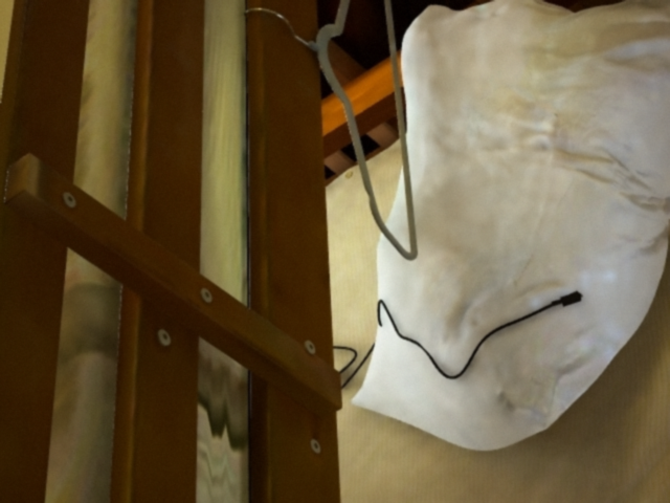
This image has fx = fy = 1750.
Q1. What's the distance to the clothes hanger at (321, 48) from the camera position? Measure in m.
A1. 1.89m.

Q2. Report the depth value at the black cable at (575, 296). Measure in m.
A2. 2.12m.

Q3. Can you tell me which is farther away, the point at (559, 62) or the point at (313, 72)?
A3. The point at (559, 62).

